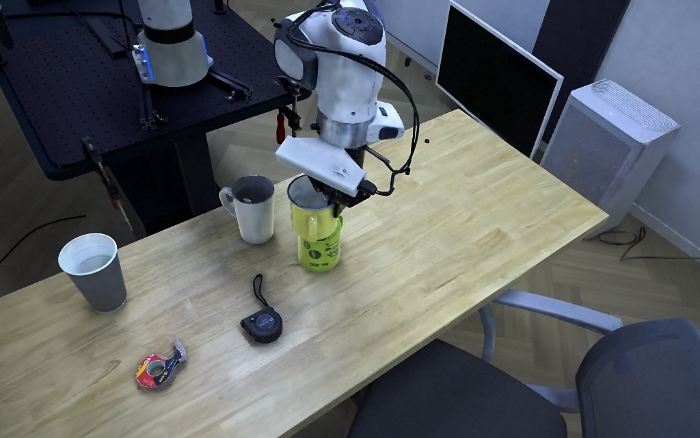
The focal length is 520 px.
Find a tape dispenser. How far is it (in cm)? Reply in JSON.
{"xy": [164, 377], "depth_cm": 85.5}
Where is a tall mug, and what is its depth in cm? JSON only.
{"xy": [260, 212], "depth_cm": 101.7}
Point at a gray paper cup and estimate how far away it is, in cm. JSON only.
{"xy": [88, 254], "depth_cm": 92.8}
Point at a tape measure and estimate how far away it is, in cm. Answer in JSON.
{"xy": [264, 320], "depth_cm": 92.5}
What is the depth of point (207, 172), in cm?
142.2
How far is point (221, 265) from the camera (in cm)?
104.7
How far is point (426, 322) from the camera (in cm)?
98.4
